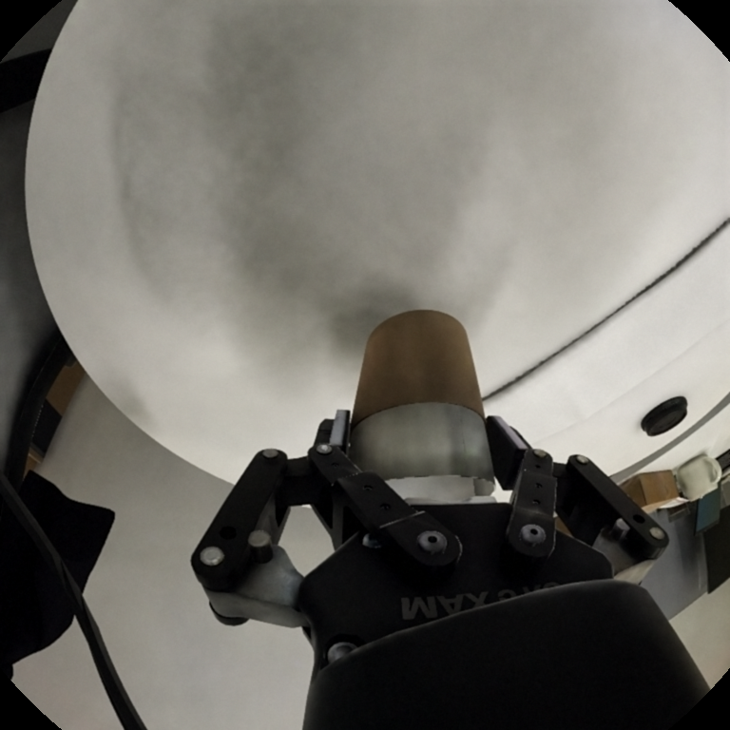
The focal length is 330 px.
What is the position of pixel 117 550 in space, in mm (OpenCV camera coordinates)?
(-695, 522, 626)

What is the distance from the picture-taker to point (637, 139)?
10.4 centimetres

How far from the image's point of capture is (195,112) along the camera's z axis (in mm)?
113

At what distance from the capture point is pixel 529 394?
0.889 ft

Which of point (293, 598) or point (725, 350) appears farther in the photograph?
point (725, 350)

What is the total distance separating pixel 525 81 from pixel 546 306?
0.149 metres

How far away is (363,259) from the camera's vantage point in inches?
7.30

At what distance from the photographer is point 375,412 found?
0.139m

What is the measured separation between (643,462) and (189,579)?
113.6 cm

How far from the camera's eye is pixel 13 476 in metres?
0.192

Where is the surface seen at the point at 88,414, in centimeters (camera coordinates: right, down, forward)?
(-96.4, 17.4, 84.7)

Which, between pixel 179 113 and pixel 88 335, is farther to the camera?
pixel 88 335

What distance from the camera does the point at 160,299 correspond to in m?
0.208

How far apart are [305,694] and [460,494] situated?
33.54 inches

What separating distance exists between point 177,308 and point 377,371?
0.165 meters

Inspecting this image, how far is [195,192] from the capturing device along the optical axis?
0.148 meters

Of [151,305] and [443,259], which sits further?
[151,305]

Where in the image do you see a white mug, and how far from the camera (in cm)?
[691, 481], 48.5 cm
